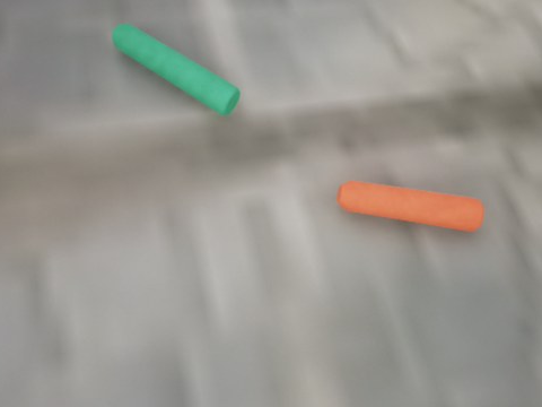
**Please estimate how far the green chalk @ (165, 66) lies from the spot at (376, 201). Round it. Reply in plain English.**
Straight-line distance, the green chalk @ (165, 66) to the spot at (376, 201): 7 cm.

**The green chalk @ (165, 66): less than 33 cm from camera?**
yep

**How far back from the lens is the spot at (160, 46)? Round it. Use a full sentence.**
Relative to the camera, the spot at (160, 46) sits at a depth of 15 cm.

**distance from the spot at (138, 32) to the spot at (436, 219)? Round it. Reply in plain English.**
Straight-line distance, the spot at (138, 32) to the spot at (436, 219): 10 cm.

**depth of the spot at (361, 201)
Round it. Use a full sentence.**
Measured from the camera, the spot at (361, 201) is 14 cm away.

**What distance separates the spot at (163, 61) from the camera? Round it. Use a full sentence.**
Relative to the camera, the spot at (163, 61) sits at a depth of 15 cm.

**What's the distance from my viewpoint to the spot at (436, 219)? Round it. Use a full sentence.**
The spot at (436, 219) lies at roughly 14 cm from the camera.

